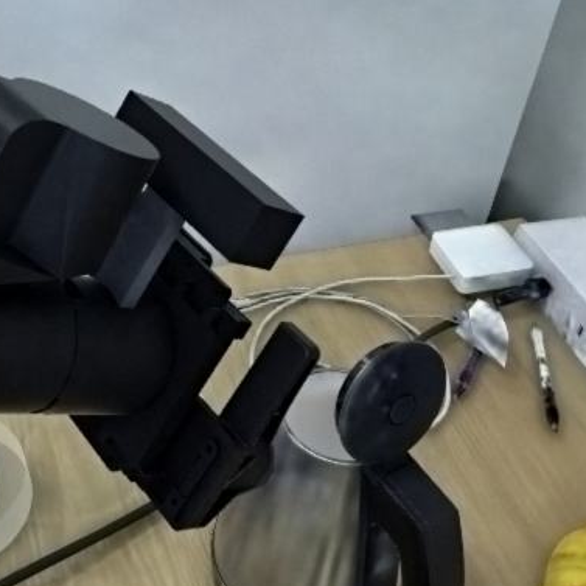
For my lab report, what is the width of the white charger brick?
8.8 cm or so.
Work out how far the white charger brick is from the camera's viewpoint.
I'd estimate 95.6 cm.
